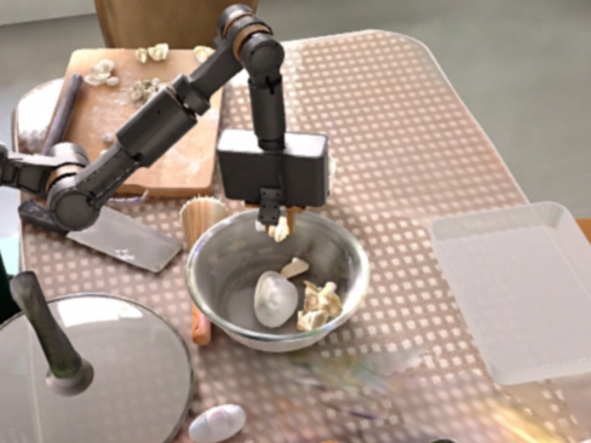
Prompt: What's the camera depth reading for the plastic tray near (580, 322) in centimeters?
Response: 132.4 cm.

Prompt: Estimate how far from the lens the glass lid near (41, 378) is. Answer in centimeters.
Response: 119.8 cm.

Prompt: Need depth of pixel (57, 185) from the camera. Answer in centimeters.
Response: 115.9 cm.

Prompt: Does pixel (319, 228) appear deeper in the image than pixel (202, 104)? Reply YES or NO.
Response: YES.

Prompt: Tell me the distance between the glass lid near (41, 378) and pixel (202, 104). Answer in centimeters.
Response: 42.3 cm.

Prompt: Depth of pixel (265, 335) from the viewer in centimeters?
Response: 118.8 cm.

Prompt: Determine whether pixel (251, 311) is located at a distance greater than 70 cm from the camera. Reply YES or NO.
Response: YES.

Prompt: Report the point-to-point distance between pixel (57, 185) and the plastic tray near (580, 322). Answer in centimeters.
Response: 74.4 cm.

